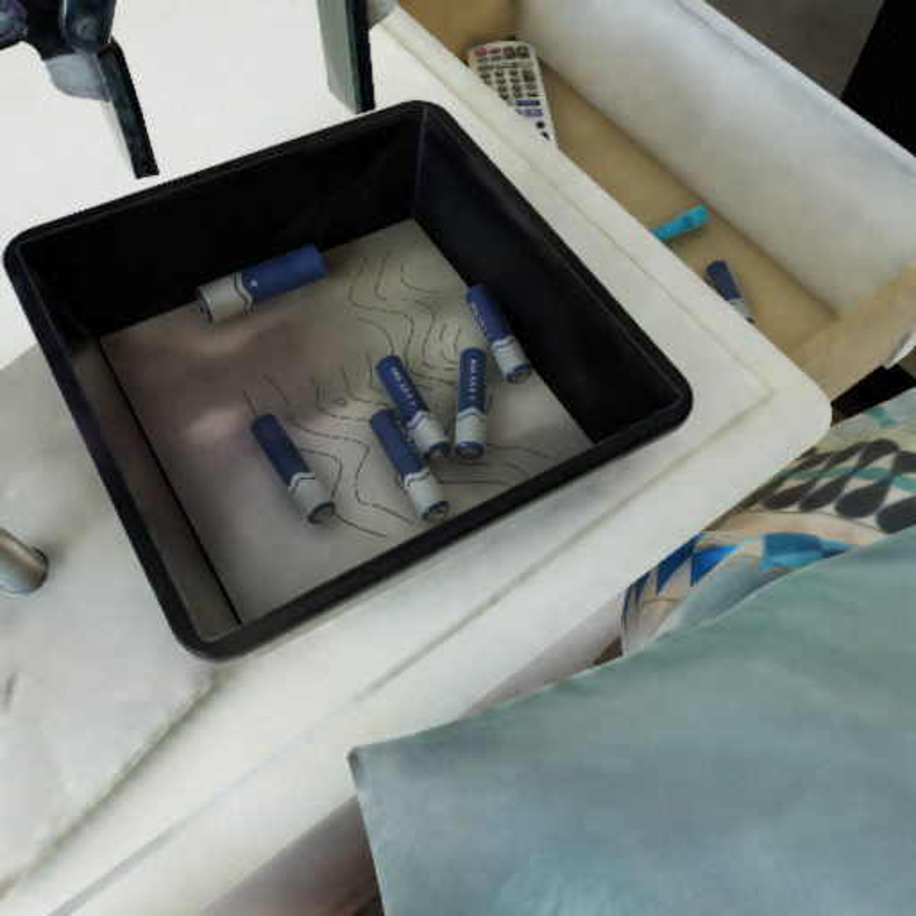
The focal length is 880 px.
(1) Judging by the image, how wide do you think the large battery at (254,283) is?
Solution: 1.3 cm
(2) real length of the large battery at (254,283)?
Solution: 5.0 cm
